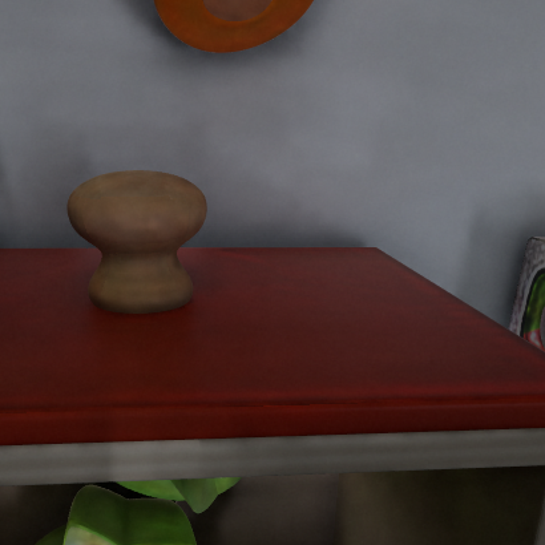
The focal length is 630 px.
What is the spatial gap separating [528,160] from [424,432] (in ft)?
0.371

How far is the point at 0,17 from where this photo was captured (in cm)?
14.0

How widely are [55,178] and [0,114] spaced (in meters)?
0.018

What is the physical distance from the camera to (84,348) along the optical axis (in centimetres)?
8.6

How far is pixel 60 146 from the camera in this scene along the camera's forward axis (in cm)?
14.8

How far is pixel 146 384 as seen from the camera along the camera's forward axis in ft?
0.248

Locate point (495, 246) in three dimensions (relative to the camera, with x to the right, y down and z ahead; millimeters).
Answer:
(58, -6, 174)

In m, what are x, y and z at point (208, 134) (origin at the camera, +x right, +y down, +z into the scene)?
(-0.016, -0.032, 0.154)

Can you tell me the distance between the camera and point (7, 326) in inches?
3.69

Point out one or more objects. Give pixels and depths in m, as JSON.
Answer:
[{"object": "green star-shaped toy", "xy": [104, 539], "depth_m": 0.136}]

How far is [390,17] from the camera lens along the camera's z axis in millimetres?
155

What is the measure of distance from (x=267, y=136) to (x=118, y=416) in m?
0.101

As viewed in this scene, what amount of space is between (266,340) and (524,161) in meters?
0.107

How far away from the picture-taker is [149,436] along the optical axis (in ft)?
0.231

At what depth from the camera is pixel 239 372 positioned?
81 mm
